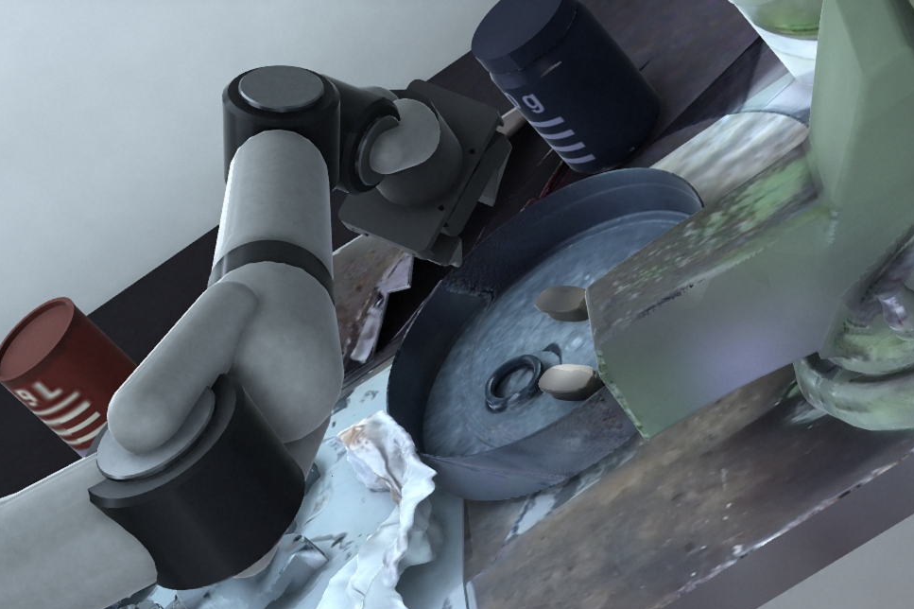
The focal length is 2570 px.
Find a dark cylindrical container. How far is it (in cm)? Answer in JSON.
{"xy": [558, 83], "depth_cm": 184.8}
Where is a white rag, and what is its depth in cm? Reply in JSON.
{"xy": [368, 443], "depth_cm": 175.5}
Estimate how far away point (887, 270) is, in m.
1.46
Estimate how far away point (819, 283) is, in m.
1.48
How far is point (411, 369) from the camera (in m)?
1.83
